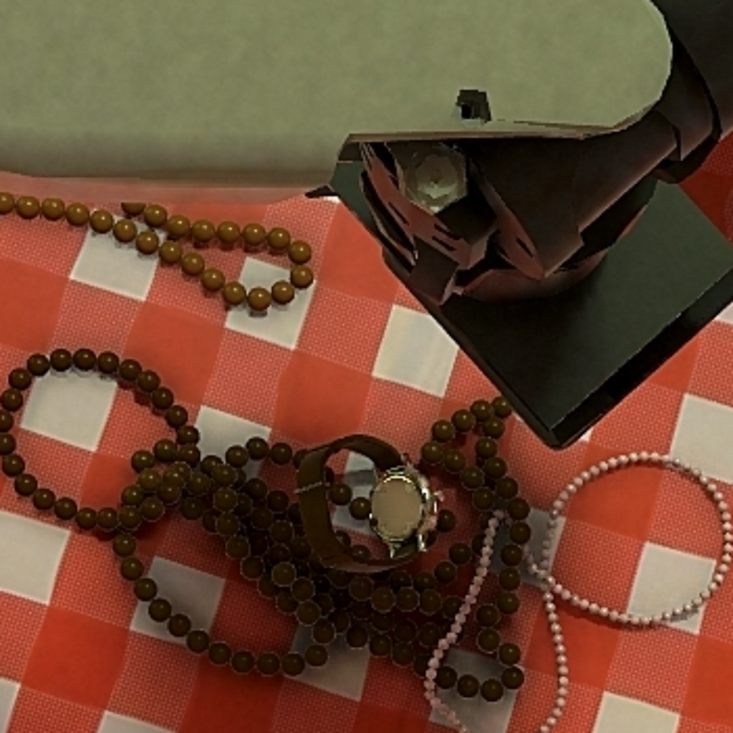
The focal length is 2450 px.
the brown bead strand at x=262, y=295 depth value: 0.81 meters
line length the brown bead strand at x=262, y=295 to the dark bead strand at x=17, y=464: 0.10 meters
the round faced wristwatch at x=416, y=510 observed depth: 0.79 meters
